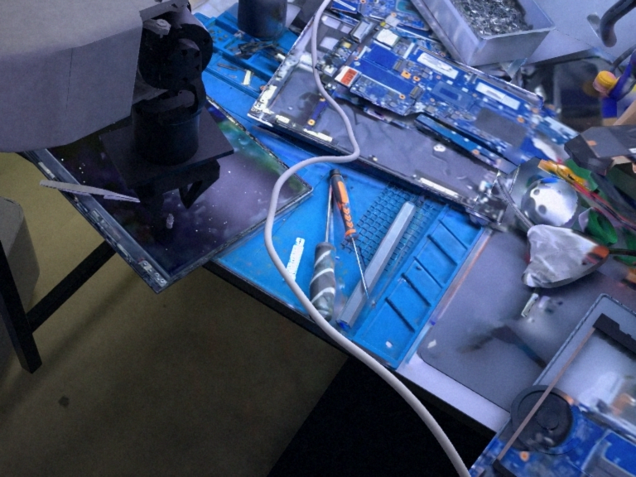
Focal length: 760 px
Question: Give me the depth of the grey bar seen at (388,243). Report lengths in cm.
Answer: 80.4 centimetres.

Question: Does the gap between the lens and the grey screw tray seen at (510,50) exceed 41 centimetres? True or false?
Answer: True.

Question: Which one is less deep in the scene, the blue motherboard seen at (403,83) or the spot at (13,339)?
Answer: The blue motherboard seen at (403,83).

Question: Is it the case that the crumpled wrapping seen at (575,251) is closer to the camera than the spot at (365,37)? True or false?
Answer: True.

